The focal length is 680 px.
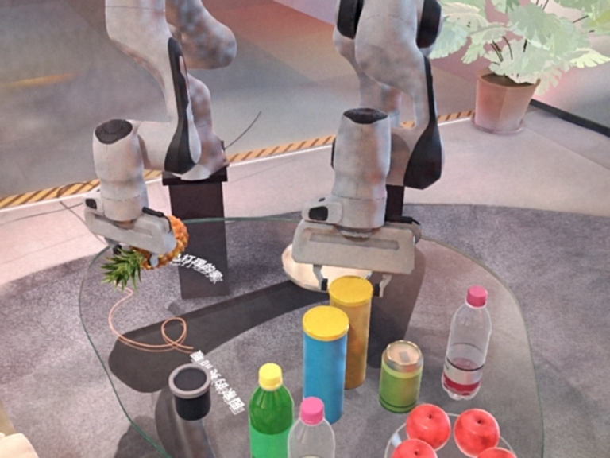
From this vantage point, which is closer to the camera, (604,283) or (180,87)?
(180,87)

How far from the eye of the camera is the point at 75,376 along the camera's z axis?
5.670ft

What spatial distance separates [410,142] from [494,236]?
4.234 ft

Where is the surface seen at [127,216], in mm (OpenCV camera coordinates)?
(-340, -24, 1310)

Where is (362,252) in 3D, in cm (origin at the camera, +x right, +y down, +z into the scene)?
(9.2, 3.7, 109.3)

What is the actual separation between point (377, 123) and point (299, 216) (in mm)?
1361

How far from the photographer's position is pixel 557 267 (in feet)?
7.070

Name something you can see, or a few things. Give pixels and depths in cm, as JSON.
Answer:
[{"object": "water bottle", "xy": [460, 376], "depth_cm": 113.7}, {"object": "green can", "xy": [403, 399], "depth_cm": 112.5}, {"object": "small black cup", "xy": [187, 393], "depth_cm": 109.6}, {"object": "red apple", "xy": [437, 428], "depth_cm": 104.2}, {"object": "blue canister", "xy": [330, 375], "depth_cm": 106.8}, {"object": "pineapple", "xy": [123, 273], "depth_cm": 137.4}]

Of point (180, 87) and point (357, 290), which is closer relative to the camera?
point (357, 290)

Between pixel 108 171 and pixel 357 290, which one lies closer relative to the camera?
pixel 357 290

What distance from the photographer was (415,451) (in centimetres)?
100.8

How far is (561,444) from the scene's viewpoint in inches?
62.03

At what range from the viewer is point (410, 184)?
112.7 cm

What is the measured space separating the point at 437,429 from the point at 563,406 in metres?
0.775

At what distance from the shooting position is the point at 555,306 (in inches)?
78.48

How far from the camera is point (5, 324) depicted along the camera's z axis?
1889 mm

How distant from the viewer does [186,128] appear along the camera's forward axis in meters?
1.316

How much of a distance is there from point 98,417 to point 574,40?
2.096 metres
